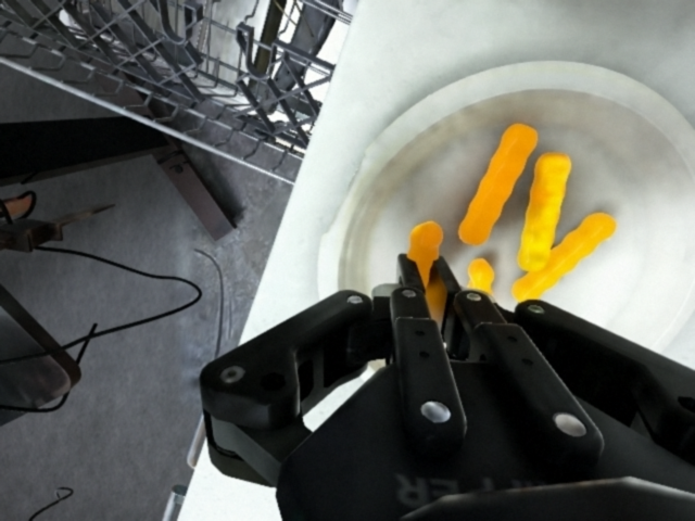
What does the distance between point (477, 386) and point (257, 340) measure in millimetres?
56

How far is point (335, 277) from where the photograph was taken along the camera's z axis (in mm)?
172

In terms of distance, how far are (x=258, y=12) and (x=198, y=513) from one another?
78.2 cm

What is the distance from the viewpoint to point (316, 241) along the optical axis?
186 mm

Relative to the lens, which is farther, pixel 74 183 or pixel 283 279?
pixel 74 183

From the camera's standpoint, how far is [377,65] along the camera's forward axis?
15.6 cm

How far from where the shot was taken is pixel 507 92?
14.1 cm

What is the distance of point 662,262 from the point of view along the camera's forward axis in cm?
17.6

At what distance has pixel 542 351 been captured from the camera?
121mm

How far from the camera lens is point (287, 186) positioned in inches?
41.75

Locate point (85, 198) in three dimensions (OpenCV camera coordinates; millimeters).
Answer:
(-753, -179, 1090)

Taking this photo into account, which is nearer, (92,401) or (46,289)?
(46,289)

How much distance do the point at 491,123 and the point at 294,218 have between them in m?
0.096

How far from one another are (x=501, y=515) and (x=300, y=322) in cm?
7.5

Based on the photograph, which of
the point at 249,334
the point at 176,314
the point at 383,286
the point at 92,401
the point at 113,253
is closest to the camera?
the point at 383,286

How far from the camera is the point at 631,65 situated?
153 millimetres

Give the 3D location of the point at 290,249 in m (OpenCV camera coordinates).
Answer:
(-0.028, -0.006, 0.188)
